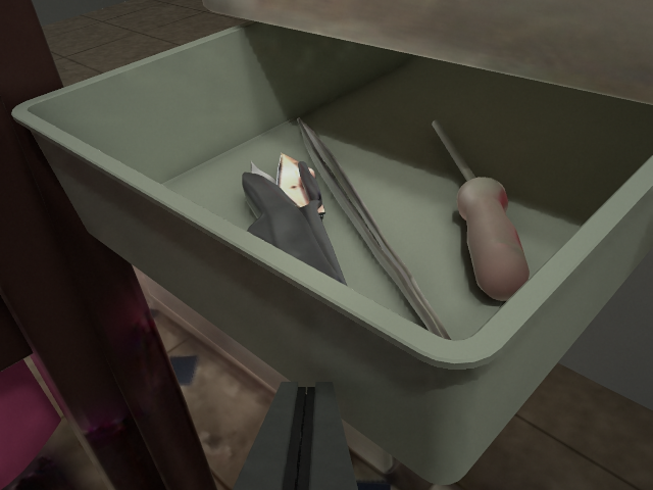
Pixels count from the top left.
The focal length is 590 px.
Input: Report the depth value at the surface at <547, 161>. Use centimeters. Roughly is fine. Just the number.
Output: 27
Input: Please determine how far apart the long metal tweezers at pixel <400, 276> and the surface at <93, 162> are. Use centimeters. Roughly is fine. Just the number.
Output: 10
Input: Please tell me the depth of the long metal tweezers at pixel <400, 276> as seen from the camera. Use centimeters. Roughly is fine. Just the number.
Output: 20
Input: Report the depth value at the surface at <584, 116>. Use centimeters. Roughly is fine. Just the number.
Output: 30
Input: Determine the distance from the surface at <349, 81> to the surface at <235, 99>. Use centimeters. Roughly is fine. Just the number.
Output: 8
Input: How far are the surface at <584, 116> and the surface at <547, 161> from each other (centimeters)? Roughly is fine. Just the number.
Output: 5
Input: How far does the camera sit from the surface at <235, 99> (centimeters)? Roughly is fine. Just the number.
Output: 30
